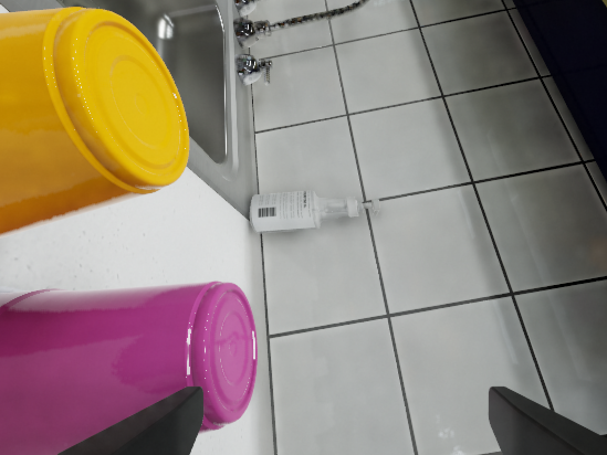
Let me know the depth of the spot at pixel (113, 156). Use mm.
99 millimetres
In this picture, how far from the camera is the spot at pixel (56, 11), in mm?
95 millimetres
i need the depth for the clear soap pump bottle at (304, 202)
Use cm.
55.6 centimetres
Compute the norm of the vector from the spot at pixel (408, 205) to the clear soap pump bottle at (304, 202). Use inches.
7.5 inches
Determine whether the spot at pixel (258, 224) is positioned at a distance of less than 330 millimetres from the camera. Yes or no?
no
